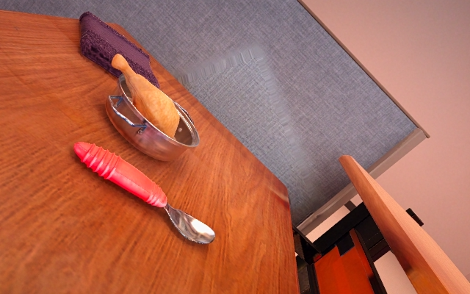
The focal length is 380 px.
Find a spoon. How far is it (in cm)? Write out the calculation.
Pixel: (105, 160)
Endpoints: (76, 142), (213, 240)
Span in the image = √((213 - 76)² + (240 - 142)²) = 168 px
Real span ≈ 13.1 cm
Depth = focal length × real span / span in the image = 380 × 13.1 / 168 = 29.6 cm
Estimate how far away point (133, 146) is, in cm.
34.8
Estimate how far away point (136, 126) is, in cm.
31.6
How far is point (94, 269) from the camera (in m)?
0.210
